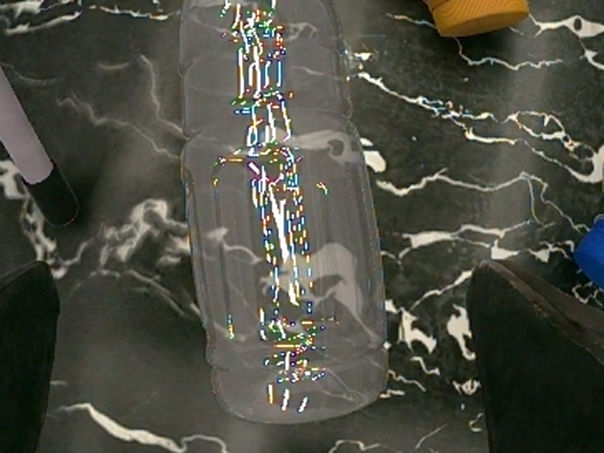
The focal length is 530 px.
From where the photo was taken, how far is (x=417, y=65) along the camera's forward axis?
218 millimetres

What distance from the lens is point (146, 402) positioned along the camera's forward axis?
8.60 inches

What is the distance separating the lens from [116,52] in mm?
227

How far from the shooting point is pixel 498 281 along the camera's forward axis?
0.095m

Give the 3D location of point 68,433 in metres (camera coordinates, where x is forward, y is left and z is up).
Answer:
(0.220, 0.110, -0.097)

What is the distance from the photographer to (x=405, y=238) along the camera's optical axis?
0.215 meters

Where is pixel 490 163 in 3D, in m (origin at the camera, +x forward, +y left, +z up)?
(0.214, -0.079, 0.027)

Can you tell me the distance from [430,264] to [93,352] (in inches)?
5.99

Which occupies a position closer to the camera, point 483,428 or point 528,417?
point 528,417

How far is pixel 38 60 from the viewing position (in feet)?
0.753

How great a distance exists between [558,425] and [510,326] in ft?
0.075

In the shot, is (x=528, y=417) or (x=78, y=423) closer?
(x=528, y=417)

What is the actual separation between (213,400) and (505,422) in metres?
0.154

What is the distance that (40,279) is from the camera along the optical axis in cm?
9.8

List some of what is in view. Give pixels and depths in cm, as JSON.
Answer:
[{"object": "clear plastic bottle", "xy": [302, 256], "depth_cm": 15.2}]

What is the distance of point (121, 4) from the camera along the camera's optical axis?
0.228 metres

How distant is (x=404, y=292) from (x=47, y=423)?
17.7 centimetres
